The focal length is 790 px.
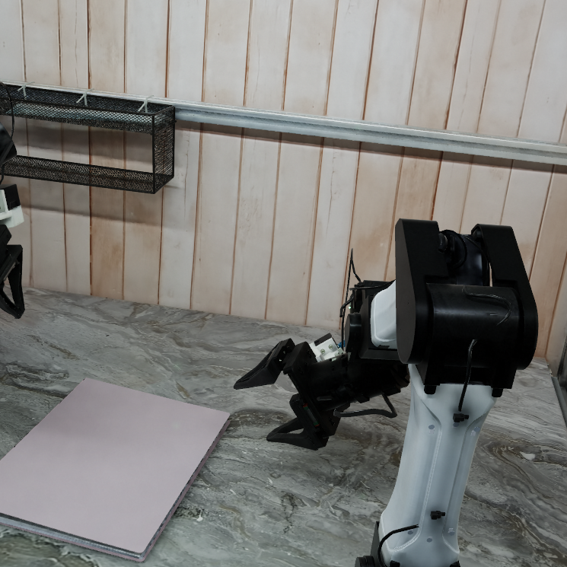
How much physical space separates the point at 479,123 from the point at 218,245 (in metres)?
0.512

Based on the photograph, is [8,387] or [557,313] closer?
[8,387]

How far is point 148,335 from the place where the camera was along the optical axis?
1372 millimetres

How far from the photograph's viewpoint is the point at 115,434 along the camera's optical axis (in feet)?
3.491

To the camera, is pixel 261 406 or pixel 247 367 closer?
pixel 261 406

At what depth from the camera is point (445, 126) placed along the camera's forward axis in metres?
1.325

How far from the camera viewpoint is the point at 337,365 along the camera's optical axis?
0.904 metres

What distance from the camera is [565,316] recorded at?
1411 mm

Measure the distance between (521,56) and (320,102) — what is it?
33.4 centimetres

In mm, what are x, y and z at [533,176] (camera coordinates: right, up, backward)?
(422, 181, -1330)

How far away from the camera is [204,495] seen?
99.3 centimetres

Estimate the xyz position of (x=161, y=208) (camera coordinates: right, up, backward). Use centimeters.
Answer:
(-22.6, 13.8, -146.1)

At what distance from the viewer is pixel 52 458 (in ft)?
3.295

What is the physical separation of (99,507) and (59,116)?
2.105ft

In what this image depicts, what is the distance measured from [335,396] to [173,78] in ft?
2.362

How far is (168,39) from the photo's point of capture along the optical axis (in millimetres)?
1347

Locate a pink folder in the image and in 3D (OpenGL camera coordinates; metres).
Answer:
[111, 434], at (-0.233, -0.205, -1.063)

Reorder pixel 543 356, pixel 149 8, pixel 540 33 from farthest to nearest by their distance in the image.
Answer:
pixel 543 356, pixel 149 8, pixel 540 33
